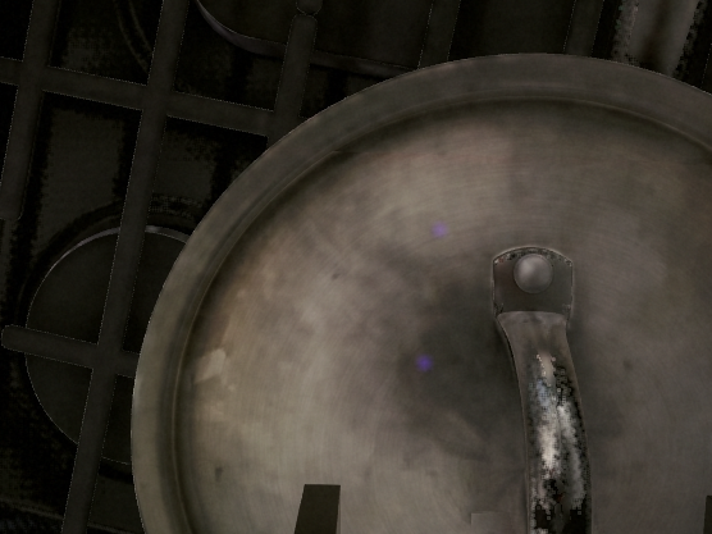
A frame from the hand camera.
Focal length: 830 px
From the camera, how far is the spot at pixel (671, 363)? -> Looks like 19.9 centimeters.
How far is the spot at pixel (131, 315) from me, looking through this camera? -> About 35.8 centimeters.
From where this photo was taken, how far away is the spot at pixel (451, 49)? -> Roughly 33.9 centimeters.
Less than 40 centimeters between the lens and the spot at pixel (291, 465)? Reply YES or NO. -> YES.
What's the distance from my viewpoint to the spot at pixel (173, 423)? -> The depth is 21.4 centimeters.
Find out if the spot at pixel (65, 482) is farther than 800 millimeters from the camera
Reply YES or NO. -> NO.
